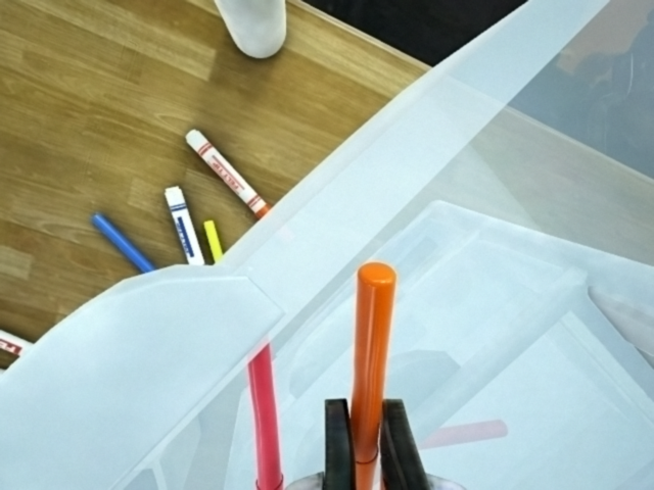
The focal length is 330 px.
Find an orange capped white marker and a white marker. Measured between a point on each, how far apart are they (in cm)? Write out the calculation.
Orange capped white marker: pixel (248, 197), depth ≈ 31.5 cm
White marker: pixel (173, 192), depth ≈ 30.7 cm
Offset across the image ≈ 6.9 cm
Depth offset = 31.5 - 30.7 = 0.8 cm
Straight-line distance = √(offset across the image² + depth offset²) = √(6.9² + 0.8²) = 6.9 cm
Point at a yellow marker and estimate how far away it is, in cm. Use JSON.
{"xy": [212, 234], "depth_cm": 32.6}
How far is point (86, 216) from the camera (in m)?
0.32
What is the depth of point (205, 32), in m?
0.29
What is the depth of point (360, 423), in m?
0.10
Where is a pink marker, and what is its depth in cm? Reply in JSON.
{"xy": [260, 376], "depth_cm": 12.0}
